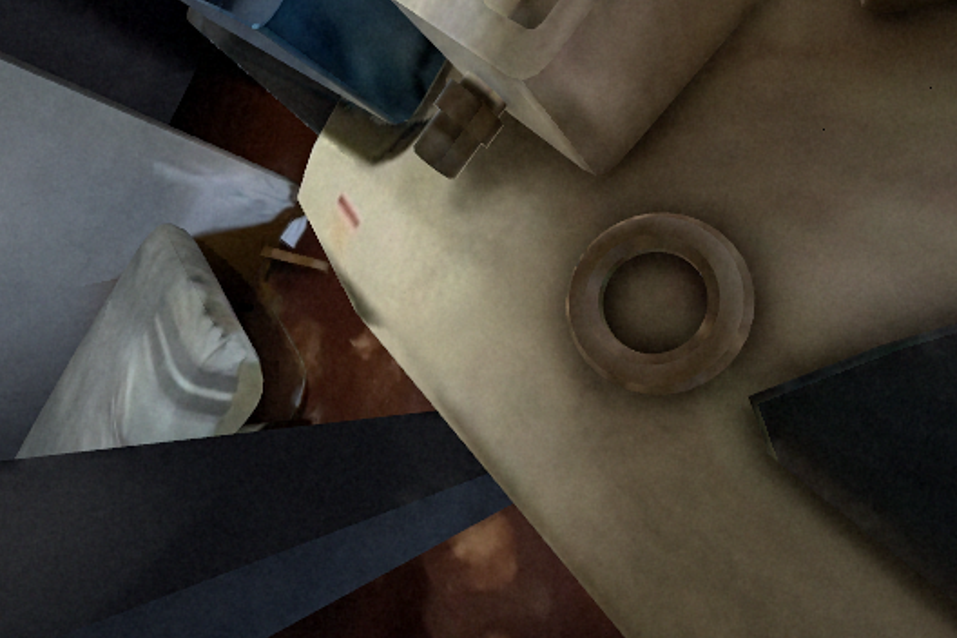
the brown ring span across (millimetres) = 35
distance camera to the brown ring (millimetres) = 70
